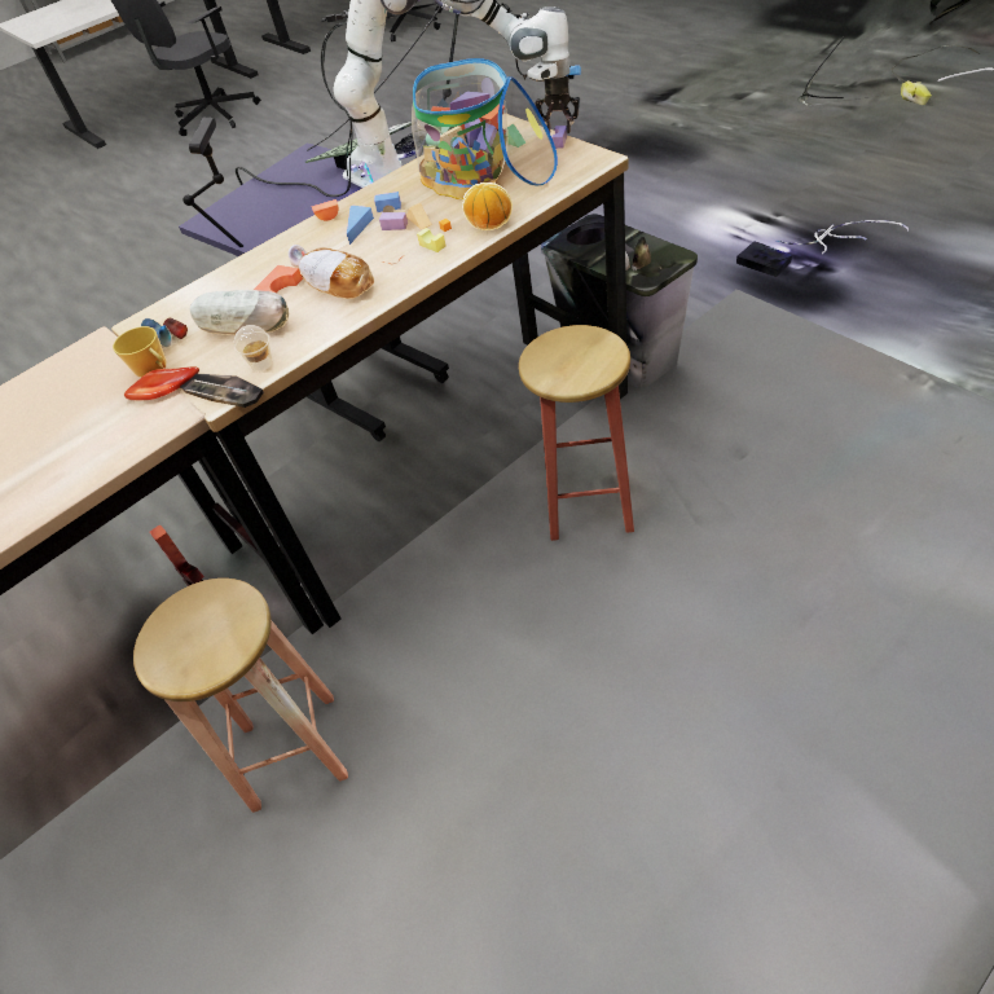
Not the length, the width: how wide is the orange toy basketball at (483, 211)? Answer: approximately 0.14m
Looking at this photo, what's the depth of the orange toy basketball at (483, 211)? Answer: approximately 2.26m
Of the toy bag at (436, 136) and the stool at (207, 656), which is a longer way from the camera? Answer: the toy bag
